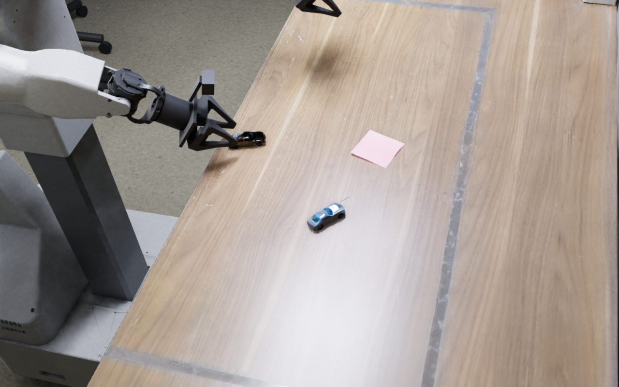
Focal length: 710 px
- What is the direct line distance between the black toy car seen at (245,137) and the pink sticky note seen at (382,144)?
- 0.26 metres
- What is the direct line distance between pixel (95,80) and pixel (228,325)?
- 0.48 metres
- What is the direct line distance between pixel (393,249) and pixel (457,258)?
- 0.10 metres
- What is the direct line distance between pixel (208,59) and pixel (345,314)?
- 2.19 metres
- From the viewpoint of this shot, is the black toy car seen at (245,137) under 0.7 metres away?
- nope
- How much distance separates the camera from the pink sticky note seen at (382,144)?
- 1.36 metres
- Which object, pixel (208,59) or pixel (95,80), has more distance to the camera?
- pixel (208,59)
